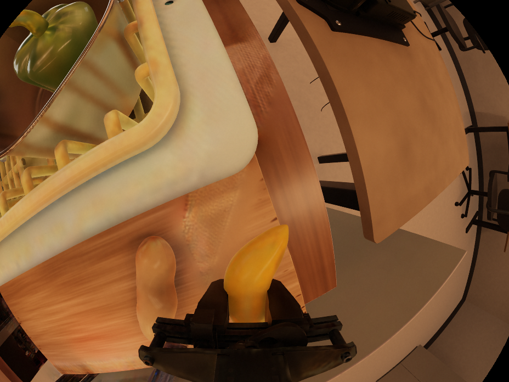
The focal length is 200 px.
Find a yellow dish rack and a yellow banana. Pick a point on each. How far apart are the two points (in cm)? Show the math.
Yellow dish rack: at (140, 138), depth ≈ 5.7 cm
Yellow banana: at (261, 269), depth ≈ 10.6 cm
Offset in the image plane ≈ 6.9 cm
Depth offset = 10.6 - 5.7 = 4.9 cm
Total distance = sqrt(offset in the image plane^2 + depth offset^2) = sqrt(6.9^2 + 4.9^2) = 8.5 cm
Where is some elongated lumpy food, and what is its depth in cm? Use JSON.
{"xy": [152, 303], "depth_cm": 13.0}
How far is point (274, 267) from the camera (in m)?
0.110
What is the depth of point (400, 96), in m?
0.199
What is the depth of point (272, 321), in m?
0.084
